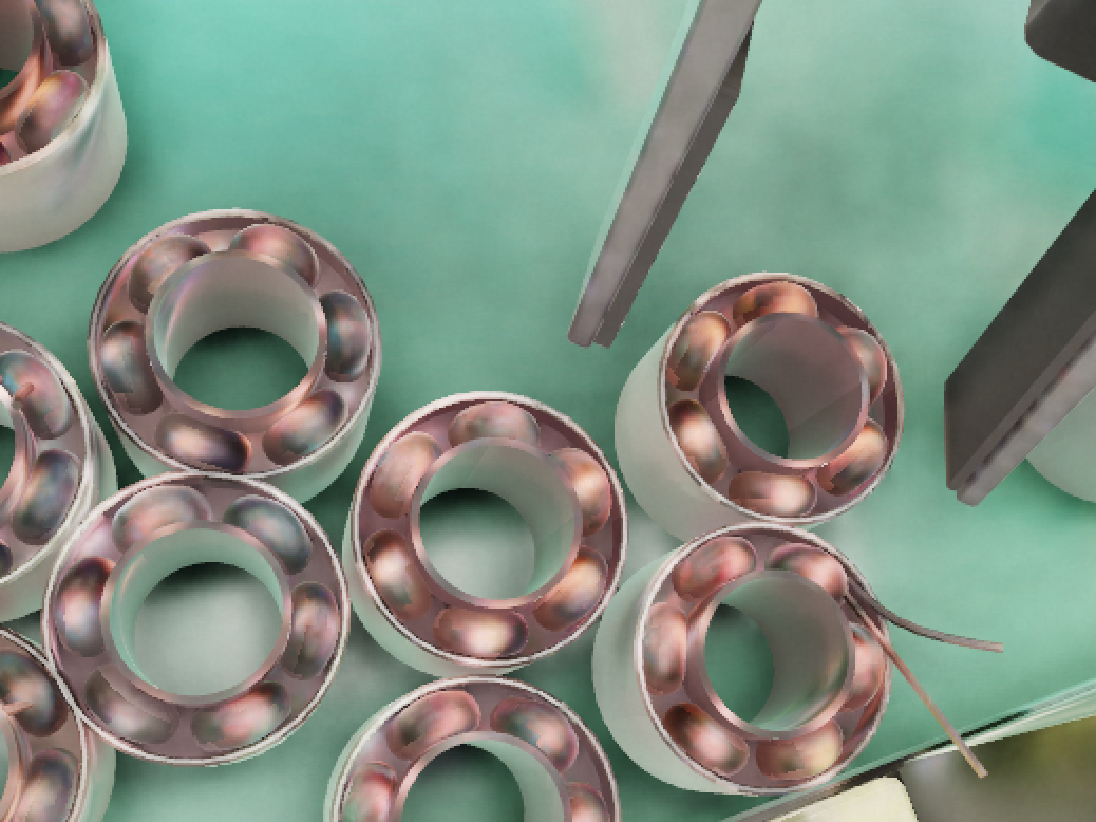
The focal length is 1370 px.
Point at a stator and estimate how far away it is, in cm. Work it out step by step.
Location: (839, 372)
Edges: (614, 419), (903, 388)
Size in the image = √((903 − 614)² + (419 − 388)²) = 291 px
Physical size ≈ 5.3 cm
Distance = focal length × physical size ÷ size in the image = 1370 × 5.3 ÷ 291 = 25.0 cm
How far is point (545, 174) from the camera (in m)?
0.269
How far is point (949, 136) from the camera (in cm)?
29.2
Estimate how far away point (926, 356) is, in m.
0.280
